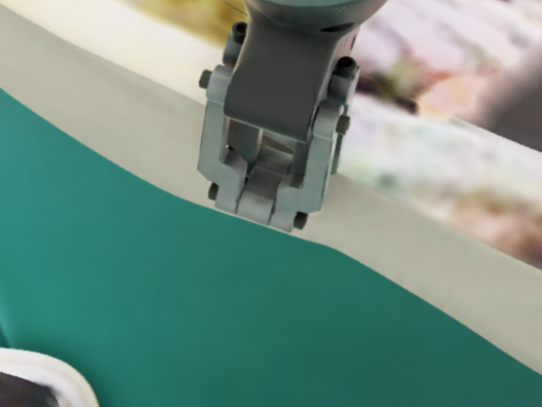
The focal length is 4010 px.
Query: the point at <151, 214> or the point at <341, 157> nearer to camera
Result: The point at <341, 157>
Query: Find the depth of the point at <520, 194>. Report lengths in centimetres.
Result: Roughly 114.3 cm
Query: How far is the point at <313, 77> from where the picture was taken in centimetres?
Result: Roughly 107.2 cm
